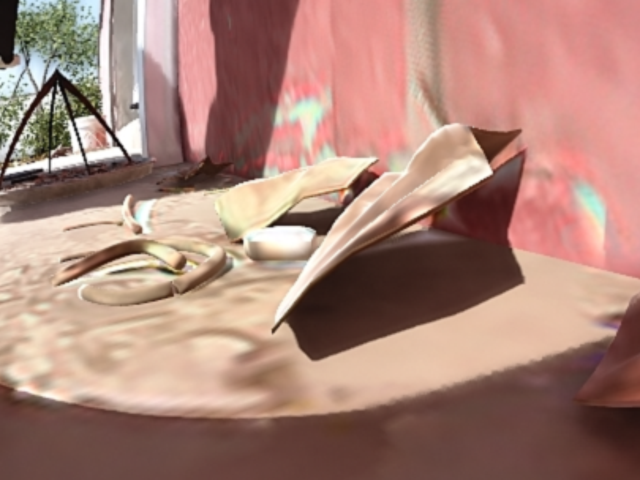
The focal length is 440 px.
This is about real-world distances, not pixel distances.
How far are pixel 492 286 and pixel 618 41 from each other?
5.5cm

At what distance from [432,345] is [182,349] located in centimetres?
4.0

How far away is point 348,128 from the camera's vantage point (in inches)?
6.01

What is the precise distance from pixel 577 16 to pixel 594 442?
0.08 meters

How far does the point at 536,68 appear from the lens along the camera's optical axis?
82mm

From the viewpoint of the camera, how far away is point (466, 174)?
58 millimetres

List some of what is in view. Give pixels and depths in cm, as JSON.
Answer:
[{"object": "dry leaf", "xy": [416, 198], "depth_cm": 5.7}, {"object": "white chip", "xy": [275, 239], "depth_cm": 10.7}, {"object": "tan leaf", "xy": [329, 177], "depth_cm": 11.9}, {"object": "shallow round dish", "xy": [48, 185], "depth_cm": 25.8}]

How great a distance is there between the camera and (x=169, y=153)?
0.41 meters

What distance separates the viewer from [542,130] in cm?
8.5

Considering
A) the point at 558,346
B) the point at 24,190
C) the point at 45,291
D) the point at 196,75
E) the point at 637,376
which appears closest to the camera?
the point at 637,376

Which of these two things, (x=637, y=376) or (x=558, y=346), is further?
(x=558, y=346)

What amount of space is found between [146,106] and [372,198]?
1.220 feet

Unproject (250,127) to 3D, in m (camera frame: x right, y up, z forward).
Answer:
(-0.040, 0.063, 0.240)

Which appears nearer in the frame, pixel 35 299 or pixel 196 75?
pixel 35 299

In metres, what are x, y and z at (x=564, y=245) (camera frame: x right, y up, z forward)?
(0.054, -0.002, 0.086)

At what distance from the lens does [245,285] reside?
0.315 feet

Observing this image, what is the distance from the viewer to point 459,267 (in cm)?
9.2

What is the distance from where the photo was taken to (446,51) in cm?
10.5
